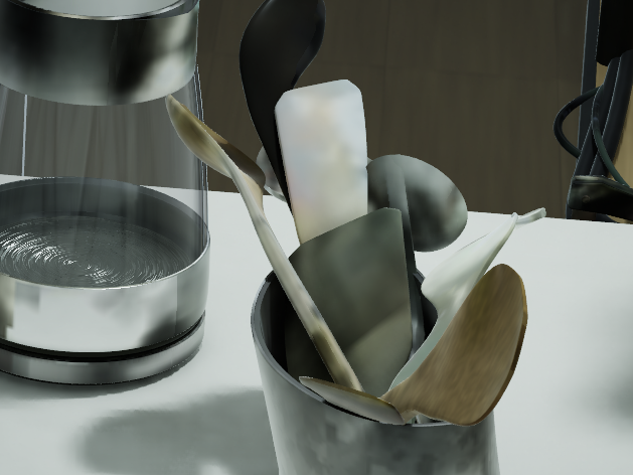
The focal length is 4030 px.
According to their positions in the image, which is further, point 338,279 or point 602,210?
point 602,210

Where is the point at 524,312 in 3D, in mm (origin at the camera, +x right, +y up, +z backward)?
(100, -36, -1945)

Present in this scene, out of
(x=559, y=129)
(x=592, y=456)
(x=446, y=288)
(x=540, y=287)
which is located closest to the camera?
(x=446, y=288)

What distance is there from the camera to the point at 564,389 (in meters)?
2.386

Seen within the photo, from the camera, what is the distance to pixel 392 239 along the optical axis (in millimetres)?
2190

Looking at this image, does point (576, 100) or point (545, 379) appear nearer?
point (545, 379)

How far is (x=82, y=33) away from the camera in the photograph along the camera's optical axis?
89.18 inches

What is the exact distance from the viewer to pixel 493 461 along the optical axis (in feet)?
6.881

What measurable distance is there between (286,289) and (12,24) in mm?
236

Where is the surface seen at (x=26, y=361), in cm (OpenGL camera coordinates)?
(-16.8, -7.2, -234.3)

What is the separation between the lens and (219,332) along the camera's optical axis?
2.424 m

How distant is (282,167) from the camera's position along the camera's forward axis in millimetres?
2239

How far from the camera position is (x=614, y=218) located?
10.025ft

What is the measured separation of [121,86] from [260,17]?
0.294ft

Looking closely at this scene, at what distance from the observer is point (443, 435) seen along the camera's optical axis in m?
2.056

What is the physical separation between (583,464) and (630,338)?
6.68 inches

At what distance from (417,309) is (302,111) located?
0.132 meters
